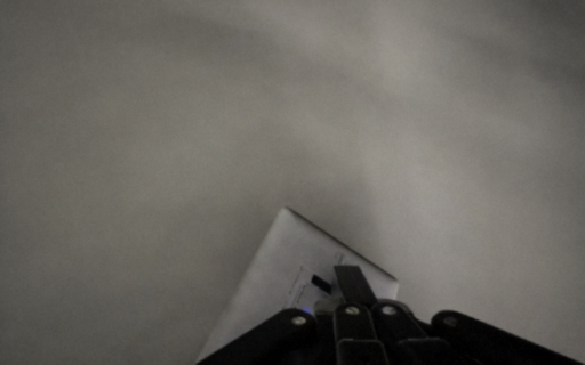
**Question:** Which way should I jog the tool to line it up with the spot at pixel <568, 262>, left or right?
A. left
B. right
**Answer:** B

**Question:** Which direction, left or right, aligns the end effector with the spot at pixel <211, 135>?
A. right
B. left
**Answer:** B

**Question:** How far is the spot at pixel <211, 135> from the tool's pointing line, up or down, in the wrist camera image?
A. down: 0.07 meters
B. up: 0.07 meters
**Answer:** B

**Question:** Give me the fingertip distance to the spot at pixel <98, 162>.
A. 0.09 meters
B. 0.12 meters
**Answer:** B

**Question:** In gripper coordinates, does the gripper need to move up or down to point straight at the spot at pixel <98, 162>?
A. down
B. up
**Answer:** B

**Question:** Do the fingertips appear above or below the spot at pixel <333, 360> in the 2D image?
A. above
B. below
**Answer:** A

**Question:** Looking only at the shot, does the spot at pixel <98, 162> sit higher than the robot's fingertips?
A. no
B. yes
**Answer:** B

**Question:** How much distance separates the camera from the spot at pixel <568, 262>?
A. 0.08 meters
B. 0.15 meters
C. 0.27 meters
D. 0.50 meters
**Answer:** C

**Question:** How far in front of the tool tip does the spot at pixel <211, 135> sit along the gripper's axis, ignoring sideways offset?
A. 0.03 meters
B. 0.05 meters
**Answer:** B

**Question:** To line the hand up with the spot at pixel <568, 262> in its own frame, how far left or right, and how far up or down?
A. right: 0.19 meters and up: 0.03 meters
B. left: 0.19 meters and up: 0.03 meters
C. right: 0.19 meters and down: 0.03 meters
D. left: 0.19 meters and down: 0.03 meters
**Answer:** C

